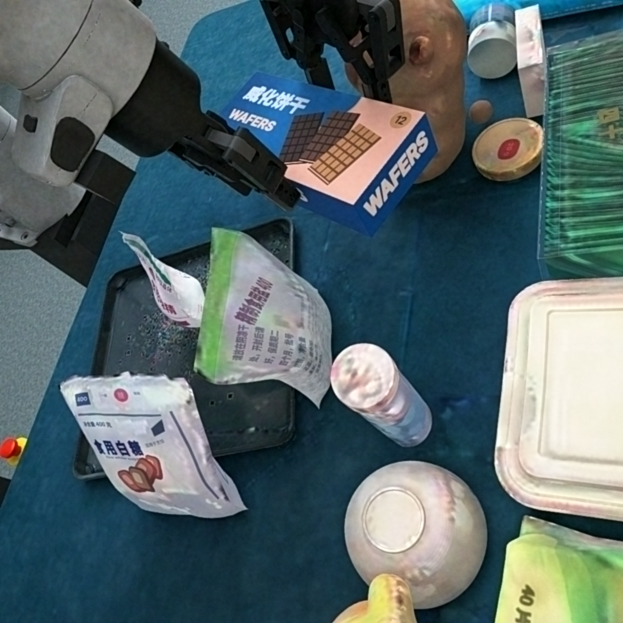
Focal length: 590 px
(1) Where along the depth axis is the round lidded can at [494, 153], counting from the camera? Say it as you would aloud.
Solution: Six hundred twenty-five millimetres
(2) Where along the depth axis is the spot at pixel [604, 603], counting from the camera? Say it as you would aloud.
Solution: Three hundred eighty-eight millimetres
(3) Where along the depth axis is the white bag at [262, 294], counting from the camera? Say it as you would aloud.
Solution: Five hundred fifty-seven millimetres
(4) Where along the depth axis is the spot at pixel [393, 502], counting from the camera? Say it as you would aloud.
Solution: Four hundred fifty-four millimetres
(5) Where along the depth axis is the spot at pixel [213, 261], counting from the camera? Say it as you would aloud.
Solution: Five hundred fifty-six millimetres
